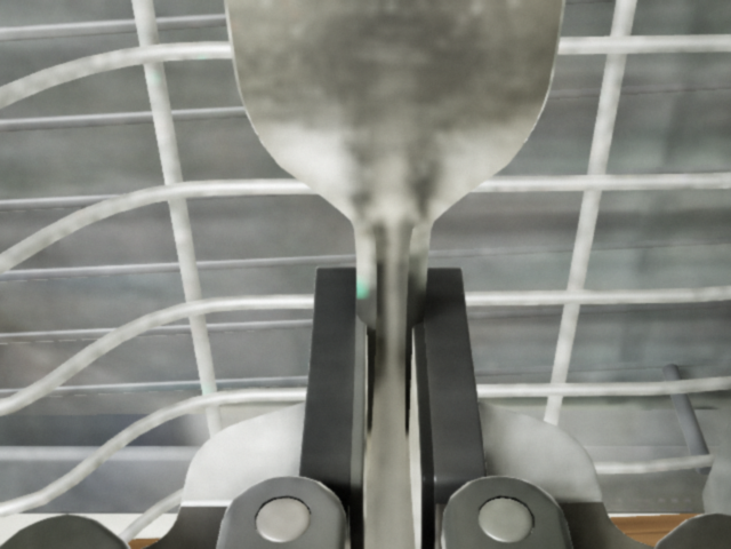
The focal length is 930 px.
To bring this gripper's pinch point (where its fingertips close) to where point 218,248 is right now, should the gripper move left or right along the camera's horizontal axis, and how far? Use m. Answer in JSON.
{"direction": "left", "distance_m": 0.043}

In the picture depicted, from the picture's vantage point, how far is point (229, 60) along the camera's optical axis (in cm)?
21.8

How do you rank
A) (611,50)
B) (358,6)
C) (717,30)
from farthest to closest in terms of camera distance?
(717,30)
(611,50)
(358,6)

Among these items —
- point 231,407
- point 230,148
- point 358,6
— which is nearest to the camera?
point 358,6

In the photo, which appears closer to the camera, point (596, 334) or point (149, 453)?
point (596, 334)

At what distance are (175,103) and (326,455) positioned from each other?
0.148m

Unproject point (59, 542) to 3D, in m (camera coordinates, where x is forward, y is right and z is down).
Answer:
(0.086, -0.028, 0.024)

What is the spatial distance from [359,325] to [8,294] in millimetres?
184

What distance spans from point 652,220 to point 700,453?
2.60 inches

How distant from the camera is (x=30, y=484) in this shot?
0.309 metres

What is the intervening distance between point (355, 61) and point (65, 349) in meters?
0.226

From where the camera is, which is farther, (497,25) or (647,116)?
(647,116)

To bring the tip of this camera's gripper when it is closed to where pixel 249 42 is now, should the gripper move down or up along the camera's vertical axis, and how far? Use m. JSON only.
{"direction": "up", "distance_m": 0.026}

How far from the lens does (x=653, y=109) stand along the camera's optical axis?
0.738 ft

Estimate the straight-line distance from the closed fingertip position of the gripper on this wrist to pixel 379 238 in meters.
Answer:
0.032

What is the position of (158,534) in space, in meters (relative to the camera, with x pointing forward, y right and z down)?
(0.359, -0.080, 0.100)

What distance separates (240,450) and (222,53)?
9.0 centimetres

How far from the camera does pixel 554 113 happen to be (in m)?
0.226

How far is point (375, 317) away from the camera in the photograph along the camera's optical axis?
0.368 feet

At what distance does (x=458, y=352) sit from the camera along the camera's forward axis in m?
0.110

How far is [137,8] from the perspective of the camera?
16.8cm

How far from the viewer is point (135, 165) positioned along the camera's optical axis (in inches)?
9.38

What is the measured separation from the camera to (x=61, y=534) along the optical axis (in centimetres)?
8.6

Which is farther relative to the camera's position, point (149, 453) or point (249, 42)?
point (149, 453)

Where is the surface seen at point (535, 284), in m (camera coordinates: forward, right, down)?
(0.263, 0.048, 0.003)

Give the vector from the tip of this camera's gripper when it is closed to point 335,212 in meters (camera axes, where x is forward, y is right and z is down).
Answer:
(0.116, -0.011, -0.023)
